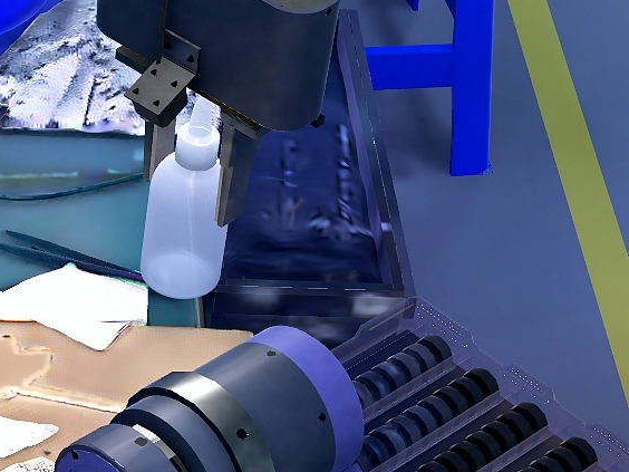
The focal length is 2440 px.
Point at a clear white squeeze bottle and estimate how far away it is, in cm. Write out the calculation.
Position in the image: (180, 193)
Edges: (146, 221), (227, 231)
Size in pixels = √((227 - 146)² + (231 - 221)²) = 82 px
Real size ≈ 5.0 cm
Depth = focal length · real size / size in pixels = 2440 · 5.0 / 82 = 148.8 cm
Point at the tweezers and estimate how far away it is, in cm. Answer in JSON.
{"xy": [55, 258], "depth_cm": 164.6}
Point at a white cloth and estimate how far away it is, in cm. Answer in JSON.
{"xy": [63, 297], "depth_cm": 161.6}
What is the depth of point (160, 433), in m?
0.852
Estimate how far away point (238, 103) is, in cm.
139.9
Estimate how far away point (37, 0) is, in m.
1.837
